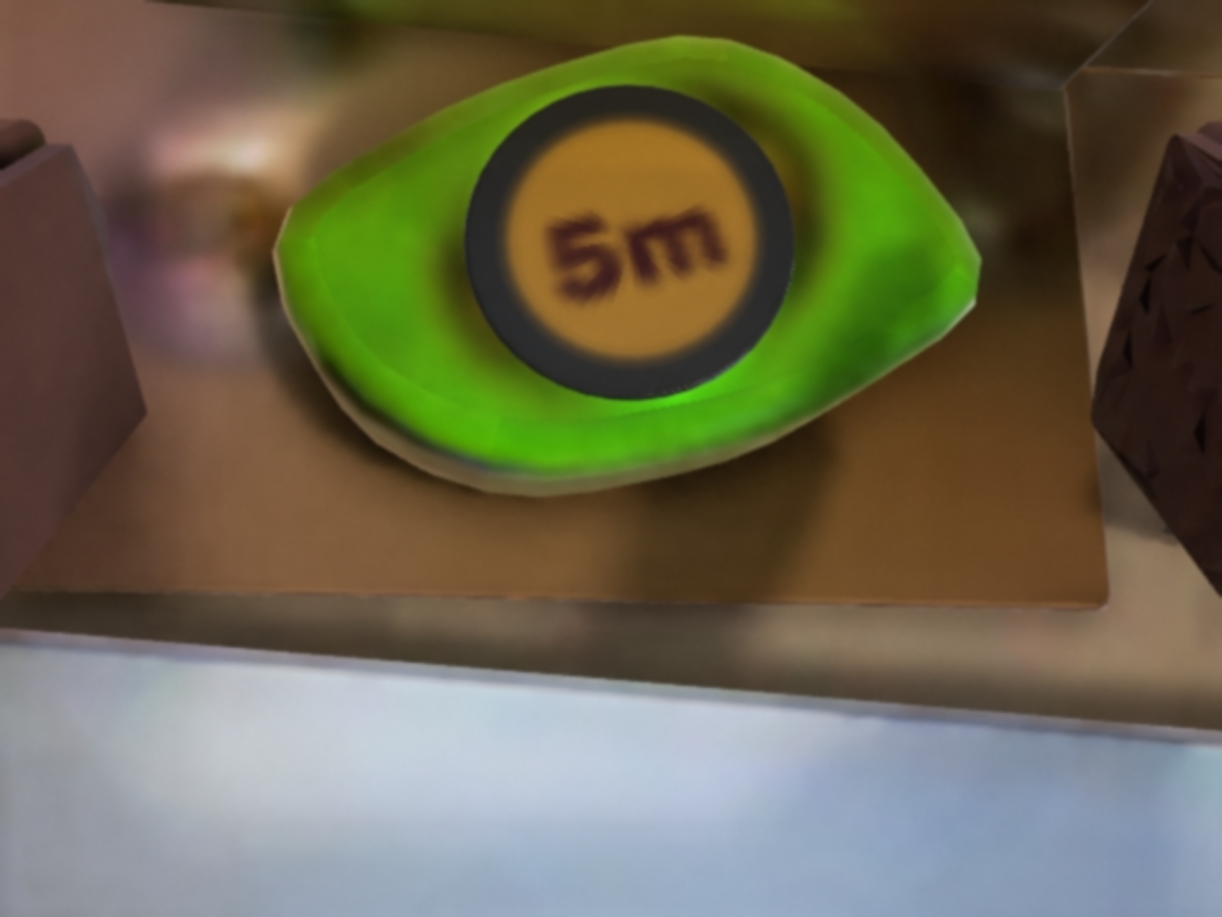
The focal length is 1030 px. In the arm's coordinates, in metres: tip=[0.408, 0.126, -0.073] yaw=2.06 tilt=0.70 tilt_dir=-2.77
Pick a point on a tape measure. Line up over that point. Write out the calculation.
Tape measure: at (594, 241)
Where the gripper would land: (596, 342)
Gap right in the image ≈ -0.001 m
Gap up in the image ≈ 0.011 m
Image right, in the arm's axes = (cos(yaw), sin(yaw)) = (cos(2.06), sin(2.06)) = (-0.470, 0.883)
Image up, in the arm's axes = (-sin(yaw), cos(yaw)) = (-0.883, -0.470)
Move = gap right * image right + gap up * image up = -0.001 * (-0.470, 0.883) + 0.011 * (-0.883, -0.470) = (-0.009, -0.006) m
New position = tip + move = (0.408, 0.126) + (-0.009, -0.006) = (0.399, 0.120) m
Distance to move = sqrt((-0.009)^2 + (-0.006)^2) = 0.011 m
Already lined up (within 0.02 m)? 0.011 < 0.02, so yes
